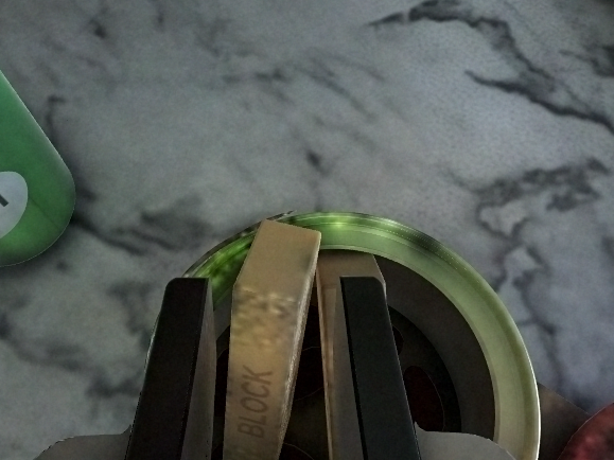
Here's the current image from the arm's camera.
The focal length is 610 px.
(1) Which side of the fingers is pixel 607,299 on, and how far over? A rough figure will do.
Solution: Right 11 cm
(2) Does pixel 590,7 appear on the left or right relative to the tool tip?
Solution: Right
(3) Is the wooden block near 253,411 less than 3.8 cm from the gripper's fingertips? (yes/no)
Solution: No
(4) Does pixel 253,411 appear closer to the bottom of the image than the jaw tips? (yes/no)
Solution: Yes
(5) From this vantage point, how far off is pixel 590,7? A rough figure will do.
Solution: 26 cm
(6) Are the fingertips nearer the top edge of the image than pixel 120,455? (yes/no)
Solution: Yes
